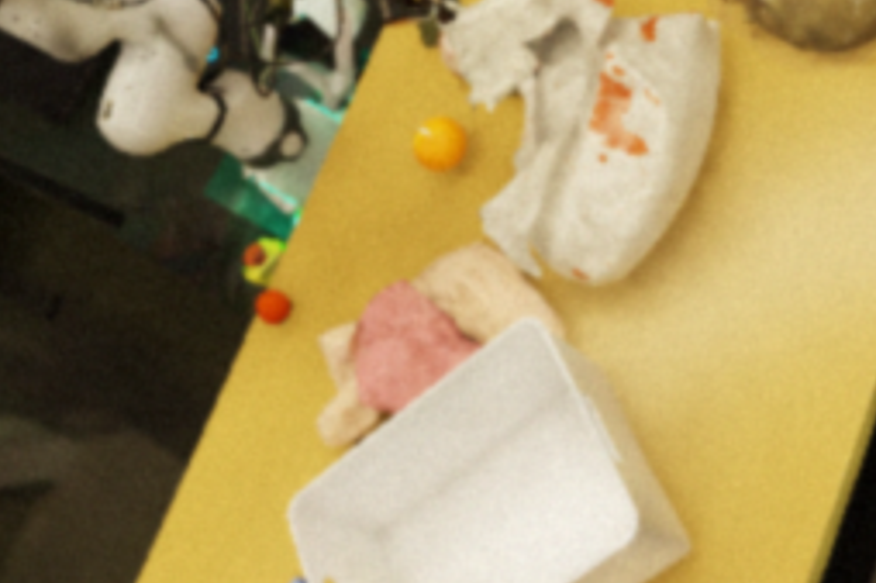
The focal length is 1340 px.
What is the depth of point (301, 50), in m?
2.08
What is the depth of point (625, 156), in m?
1.51
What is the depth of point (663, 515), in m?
1.38
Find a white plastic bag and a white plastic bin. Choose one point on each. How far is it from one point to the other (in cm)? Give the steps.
White plastic bag: at (581, 181), depth ~ 153.5 cm
White plastic bin: at (515, 529), depth ~ 154.3 cm
Difference in the image plane ~ 40.7 cm
Depth difference = 154.3 - 153.5 = 0.8 cm
Straight-line distance = sqrt(difference in the image plane**2 + depth difference**2) = sqrt(40.7**2 + 0.8**2) = 40.7 cm
